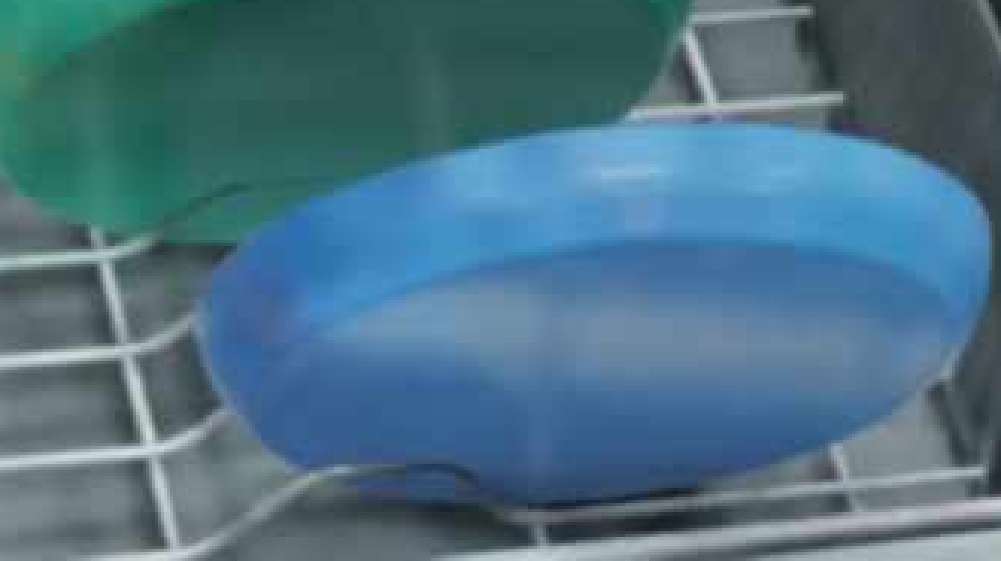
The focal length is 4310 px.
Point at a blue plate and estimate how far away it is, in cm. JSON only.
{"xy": [674, 286], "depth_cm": 93.9}
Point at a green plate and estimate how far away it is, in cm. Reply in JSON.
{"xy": [213, 53], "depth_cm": 100.2}
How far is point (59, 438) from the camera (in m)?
1.091
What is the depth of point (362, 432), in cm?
100.6
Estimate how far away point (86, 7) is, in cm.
98.6
